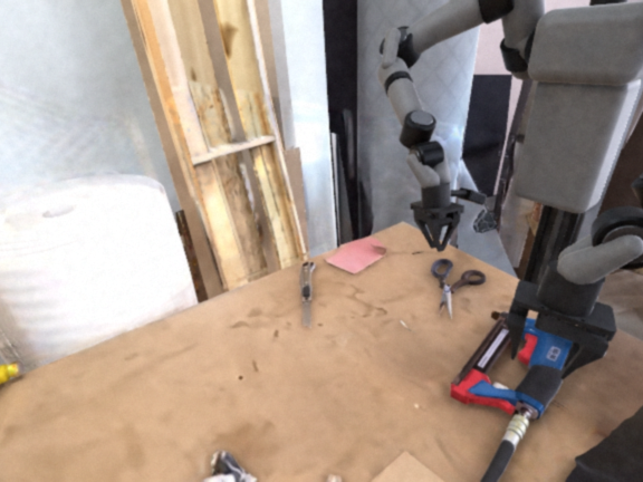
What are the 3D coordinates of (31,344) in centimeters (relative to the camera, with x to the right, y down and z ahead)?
(-58.2, 20.7, 69.7)

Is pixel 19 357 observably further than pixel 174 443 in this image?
Yes

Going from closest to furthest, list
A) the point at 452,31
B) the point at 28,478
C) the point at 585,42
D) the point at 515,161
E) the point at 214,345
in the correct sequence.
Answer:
the point at 28,478, the point at 214,345, the point at 585,42, the point at 452,31, the point at 515,161

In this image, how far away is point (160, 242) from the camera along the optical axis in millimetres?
796

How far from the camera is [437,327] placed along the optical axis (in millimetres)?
665

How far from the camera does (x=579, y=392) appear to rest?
1.772 feet

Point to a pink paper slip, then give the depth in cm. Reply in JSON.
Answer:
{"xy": [354, 254], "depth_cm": 87.7}

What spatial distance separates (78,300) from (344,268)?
543 millimetres

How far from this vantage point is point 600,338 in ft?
1.390

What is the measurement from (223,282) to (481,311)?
2.428ft

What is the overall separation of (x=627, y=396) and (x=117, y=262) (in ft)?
2.871

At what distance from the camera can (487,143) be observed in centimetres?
181.4

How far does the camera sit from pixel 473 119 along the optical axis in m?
1.794

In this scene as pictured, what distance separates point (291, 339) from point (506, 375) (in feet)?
1.149

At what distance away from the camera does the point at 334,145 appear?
154.8 centimetres

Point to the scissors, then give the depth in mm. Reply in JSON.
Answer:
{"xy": [440, 277], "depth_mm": 777}

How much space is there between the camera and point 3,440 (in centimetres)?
50.9

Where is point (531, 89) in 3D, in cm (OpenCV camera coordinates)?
(88.8, -64.2, 157.5)

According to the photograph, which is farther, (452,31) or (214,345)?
(452,31)

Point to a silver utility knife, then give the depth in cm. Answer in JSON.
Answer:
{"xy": [306, 318], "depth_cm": 69.4}
